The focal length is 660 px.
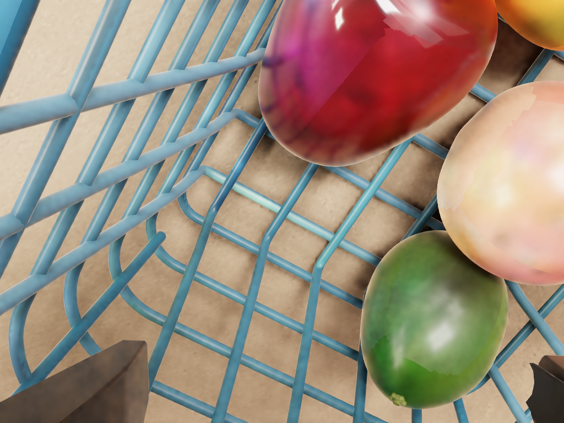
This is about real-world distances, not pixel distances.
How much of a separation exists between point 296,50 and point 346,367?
0.19m

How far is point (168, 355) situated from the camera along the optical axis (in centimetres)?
33.7

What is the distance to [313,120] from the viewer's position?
218 millimetres

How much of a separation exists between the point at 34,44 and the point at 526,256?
21.1 cm

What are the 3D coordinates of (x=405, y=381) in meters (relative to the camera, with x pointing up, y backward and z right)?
(-0.064, -0.247, 0.047)

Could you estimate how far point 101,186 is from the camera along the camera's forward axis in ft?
0.56

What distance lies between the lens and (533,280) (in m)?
0.24

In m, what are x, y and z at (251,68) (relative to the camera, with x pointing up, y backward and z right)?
(0.057, -0.262, -0.012)

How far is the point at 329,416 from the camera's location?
352mm

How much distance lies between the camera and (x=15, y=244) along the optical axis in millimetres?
143

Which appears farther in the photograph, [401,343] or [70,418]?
[401,343]

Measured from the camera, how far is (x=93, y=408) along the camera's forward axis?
0.265 feet

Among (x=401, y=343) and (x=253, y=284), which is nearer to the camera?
(x=401, y=343)

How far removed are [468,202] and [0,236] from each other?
0.511ft

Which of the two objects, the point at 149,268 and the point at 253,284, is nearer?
the point at 253,284

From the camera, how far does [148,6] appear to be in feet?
0.87

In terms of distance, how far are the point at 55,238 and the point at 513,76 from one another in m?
0.20

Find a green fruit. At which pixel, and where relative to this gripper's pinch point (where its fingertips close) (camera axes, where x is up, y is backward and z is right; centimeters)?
[423,312], offset (-0.9, -13.8, 4.4)

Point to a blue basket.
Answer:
[27,289]
